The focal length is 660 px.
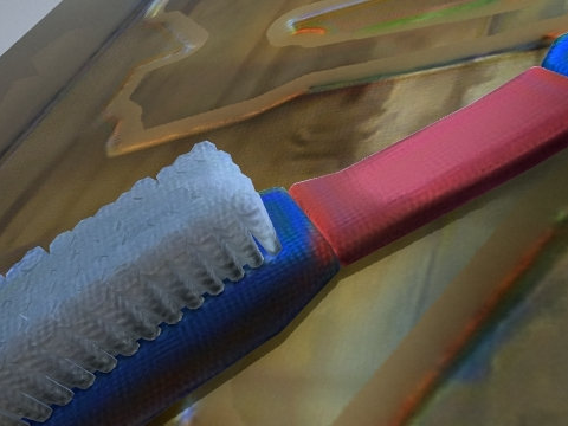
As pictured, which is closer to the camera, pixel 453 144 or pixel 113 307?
pixel 113 307

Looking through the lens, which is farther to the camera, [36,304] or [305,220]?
[305,220]

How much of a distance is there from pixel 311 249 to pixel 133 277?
0.04 m

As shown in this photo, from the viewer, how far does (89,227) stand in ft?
0.47

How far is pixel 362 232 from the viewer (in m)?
0.14

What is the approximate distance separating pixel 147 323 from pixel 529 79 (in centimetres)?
9.9

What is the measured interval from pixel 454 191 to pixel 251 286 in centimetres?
4.6

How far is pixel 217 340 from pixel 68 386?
3.1 cm

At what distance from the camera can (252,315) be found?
129 millimetres

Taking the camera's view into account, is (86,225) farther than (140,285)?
Yes

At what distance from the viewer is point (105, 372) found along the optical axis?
13.3 centimetres

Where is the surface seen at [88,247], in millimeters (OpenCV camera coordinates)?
(-39, 7, 133)

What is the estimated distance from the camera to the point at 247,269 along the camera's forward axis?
0.14m

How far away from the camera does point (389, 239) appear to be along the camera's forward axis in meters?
0.14

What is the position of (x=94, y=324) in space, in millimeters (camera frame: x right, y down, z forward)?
(-34, 20, 121)

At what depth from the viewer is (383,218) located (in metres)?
0.14

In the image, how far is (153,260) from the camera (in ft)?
0.40

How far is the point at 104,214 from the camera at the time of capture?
14.3 cm

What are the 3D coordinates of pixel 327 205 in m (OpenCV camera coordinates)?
(0.010, -0.002, 0.146)

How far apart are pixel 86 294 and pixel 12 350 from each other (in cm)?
1.6
